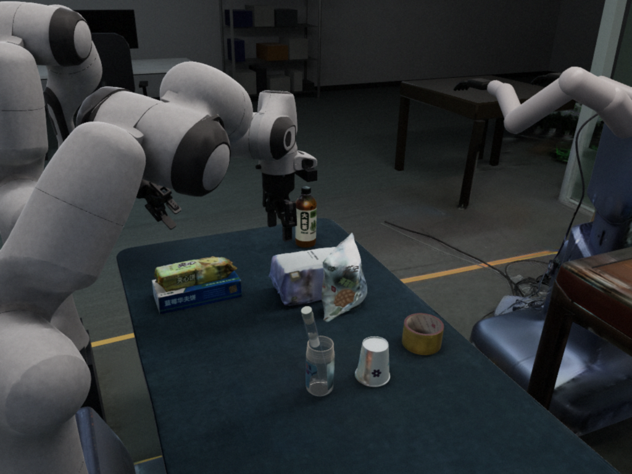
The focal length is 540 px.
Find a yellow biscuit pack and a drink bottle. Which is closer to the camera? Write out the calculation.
Yellow biscuit pack: pixel (194, 274), depth ≈ 137.6 cm
Drink bottle: pixel (307, 205), depth ≈ 163.6 cm
Depths: 137.6 < 163.6
Closer: yellow biscuit pack
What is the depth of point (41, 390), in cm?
56.1
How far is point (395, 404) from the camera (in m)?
1.082
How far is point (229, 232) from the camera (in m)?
1.796
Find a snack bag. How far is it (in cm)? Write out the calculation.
Location: (349, 276)
Edges: (323, 278), (363, 275)
Span in pixels = √((363 - 323)² + (278 - 275)²) = 40 px
Physical span ≈ 10.4 cm
Depth = focal length × physical span / span in pixels = 540 × 10.4 / 40 = 140.4 cm
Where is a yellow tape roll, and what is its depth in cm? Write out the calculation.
Location: (425, 328)
Edges: (403, 331), (442, 336)
Span in pixels = √((442 - 403)² + (336 - 331)²) = 39 px
Physical span ≈ 8.8 cm
Depth = focal length × physical span / span in pixels = 540 × 8.8 / 39 = 121.8 cm
